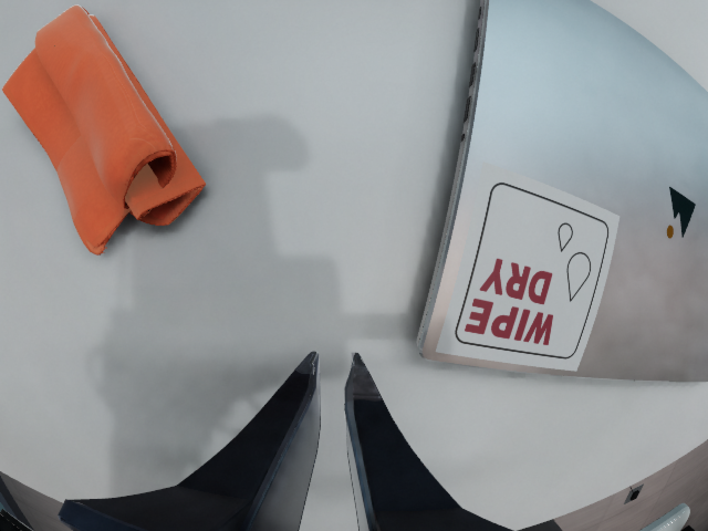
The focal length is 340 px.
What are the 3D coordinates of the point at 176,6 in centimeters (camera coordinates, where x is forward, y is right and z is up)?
(14.2, -10.6, 15.6)

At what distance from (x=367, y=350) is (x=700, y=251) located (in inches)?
9.60

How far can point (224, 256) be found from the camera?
0.163 meters

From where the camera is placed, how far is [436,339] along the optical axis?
0.492ft

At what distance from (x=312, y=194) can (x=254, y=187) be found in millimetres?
29

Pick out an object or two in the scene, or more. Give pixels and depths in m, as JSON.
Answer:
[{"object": "orange rag", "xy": [90, 122], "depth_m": 0.118}]

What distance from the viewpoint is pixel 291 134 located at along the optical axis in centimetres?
15.6

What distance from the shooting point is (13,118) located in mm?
144

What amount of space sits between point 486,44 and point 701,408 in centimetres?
40.2

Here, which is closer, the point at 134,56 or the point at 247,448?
the point at 247,448

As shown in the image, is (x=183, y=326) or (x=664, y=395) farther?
(x=664, y=395)

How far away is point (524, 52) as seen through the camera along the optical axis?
131 millimetres

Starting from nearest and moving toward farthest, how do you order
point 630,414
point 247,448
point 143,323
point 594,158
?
point 247,448, point 594,158, point 143,323, point 630,414

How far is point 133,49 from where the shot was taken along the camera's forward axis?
144 mm

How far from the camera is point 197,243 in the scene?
162 millimetres

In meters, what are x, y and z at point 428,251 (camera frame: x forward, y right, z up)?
(0.166, 0.037, 0.007)

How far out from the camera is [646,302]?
15.2 centimetres

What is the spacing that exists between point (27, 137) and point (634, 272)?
40.3 centimetres
